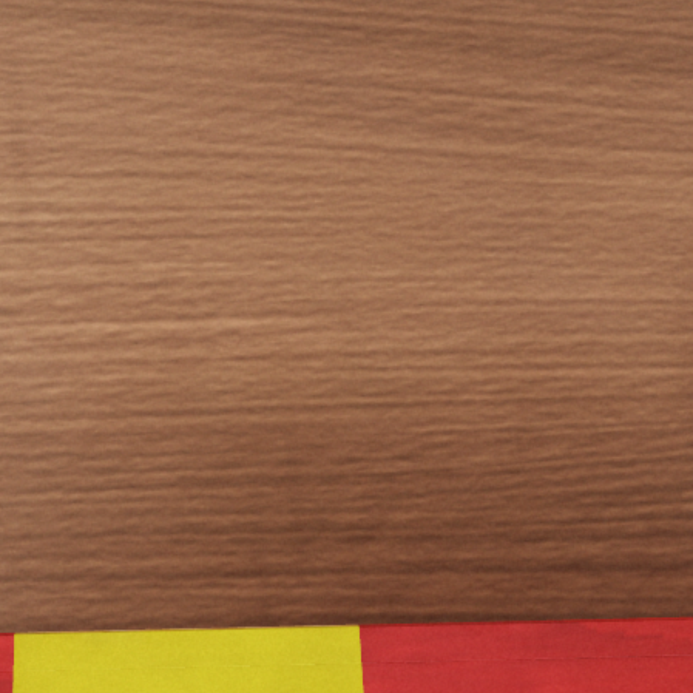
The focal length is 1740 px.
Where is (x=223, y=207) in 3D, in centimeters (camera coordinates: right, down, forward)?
(-2.4, -2.7, 33.3)

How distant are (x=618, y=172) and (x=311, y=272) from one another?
0.208ft

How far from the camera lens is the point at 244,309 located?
1.088 ft

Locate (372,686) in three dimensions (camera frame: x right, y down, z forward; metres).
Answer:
(0.002, 0.023, 0.122)

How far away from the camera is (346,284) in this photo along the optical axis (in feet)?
1.096

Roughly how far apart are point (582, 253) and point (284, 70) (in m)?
0.068

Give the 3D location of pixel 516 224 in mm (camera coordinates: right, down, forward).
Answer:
(33, -24, 339)

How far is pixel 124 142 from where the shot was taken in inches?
13.10

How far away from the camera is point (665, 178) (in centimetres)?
34.3

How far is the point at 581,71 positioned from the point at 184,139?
7.9 cm

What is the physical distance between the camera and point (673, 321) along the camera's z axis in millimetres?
340

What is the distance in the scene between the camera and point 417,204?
0.337 m

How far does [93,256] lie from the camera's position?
33.0 cm

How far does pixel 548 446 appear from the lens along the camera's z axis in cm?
33.5

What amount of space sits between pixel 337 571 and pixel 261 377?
0.039m

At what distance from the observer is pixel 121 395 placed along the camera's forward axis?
1.073ft
